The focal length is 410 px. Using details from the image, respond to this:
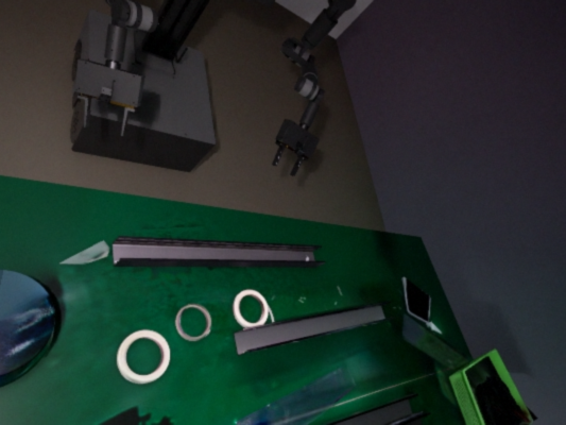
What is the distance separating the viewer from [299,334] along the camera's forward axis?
116.4 cm

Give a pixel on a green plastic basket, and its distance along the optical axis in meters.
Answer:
[473, 411], 1.400 meters

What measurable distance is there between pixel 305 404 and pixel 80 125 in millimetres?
1375

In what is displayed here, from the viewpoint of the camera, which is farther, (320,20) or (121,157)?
(121,157)

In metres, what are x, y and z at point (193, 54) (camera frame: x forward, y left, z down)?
(2.113, 0.449, -0.797)

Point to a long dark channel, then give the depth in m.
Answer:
(174, 253), 1.042 m

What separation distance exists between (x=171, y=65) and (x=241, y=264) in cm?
125.5

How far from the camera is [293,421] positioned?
104.1 centimetres

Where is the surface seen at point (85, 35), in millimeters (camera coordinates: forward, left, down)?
(1828, 850, -763)

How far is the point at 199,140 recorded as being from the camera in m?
1.89

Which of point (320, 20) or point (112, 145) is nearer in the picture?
point (320, 20)

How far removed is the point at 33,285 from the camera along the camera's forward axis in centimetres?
77.3

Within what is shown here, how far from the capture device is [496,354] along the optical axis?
63.10 inches

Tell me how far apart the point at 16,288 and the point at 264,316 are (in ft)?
1.88

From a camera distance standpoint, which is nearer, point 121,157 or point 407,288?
point 407,288

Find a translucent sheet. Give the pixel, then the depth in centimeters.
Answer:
[433, 341], 151.3 centimeters

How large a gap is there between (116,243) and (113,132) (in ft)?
3.01

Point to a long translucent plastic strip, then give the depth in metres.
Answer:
(291, 408), 1.052 metres

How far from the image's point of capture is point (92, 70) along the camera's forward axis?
1.09 meters

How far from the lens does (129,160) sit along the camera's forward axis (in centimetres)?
193.1

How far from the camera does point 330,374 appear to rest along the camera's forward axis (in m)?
1.17

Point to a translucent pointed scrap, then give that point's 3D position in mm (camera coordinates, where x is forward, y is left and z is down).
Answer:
(93, 253), at (925, 412, 90)
